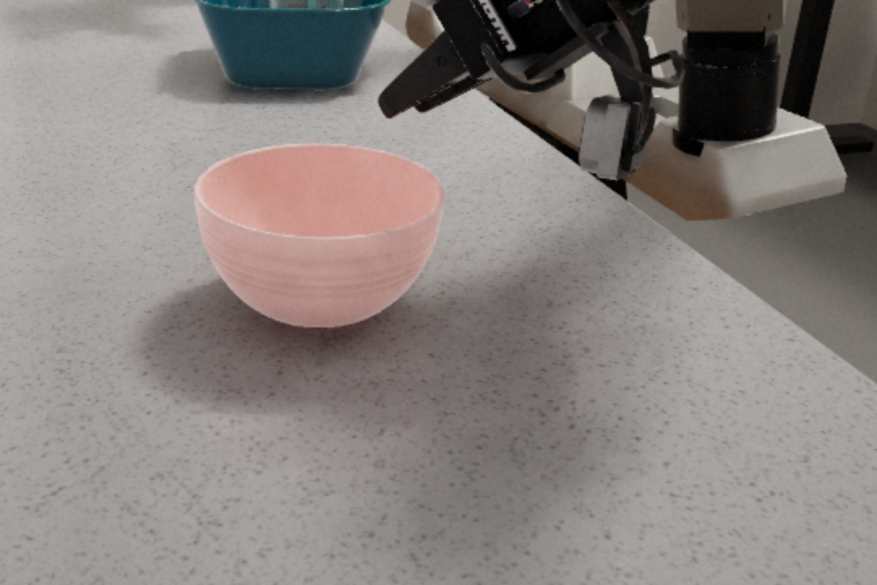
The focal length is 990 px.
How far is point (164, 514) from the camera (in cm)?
43.8
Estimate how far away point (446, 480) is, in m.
0.462
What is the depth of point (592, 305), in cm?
61.7
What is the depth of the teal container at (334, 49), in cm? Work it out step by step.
Physical size ≈ 17.5 cm
Edges: (205, 29), (377, 29)
Size in pixels = 377 - 205 = 172 px
Distance = focal length · physical size / size in pixels = 990 · 17.5 / 172 = 100.7 cm
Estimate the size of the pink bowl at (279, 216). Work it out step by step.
Physical size ≈ 13.2 cm
Edges: (201, 236), (437, 236)
Size in pixels = 437 - 201 = 236 px
